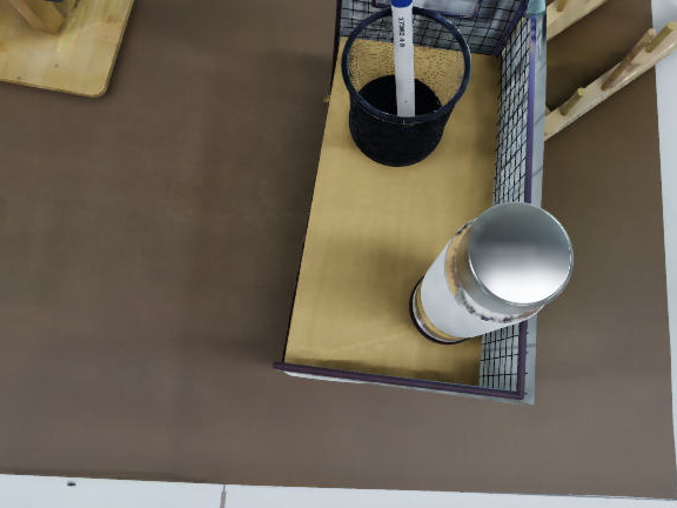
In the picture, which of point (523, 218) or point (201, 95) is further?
point (201, 95)

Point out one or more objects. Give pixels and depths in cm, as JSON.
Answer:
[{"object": "cylindrical container", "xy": [446, 307], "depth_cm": 31.7}, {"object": "black mesh pen holder", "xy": [429, 119], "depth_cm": 38.4}]

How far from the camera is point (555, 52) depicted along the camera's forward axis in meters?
0.675

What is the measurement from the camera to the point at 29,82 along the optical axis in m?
0.664

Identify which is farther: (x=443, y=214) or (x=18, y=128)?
(x=18, y=128)

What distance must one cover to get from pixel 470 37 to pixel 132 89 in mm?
396

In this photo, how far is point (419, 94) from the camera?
19.32 inches

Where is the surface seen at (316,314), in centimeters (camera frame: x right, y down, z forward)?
(-1.7, 4.9, 45.7)

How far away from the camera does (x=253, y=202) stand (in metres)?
0.641

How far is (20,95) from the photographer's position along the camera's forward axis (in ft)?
2.211

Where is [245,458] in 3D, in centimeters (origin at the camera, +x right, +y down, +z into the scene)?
(-9.4, 20.7, 58.4)

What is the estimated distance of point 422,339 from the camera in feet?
1.480

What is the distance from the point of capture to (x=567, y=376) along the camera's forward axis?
1.948ft

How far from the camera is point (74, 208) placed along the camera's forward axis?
0.644 metres

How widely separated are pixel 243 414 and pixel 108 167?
31.3 cm

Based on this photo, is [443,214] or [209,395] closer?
[443,214]

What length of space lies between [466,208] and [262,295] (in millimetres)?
253

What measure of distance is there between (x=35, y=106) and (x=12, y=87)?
0.037 metres
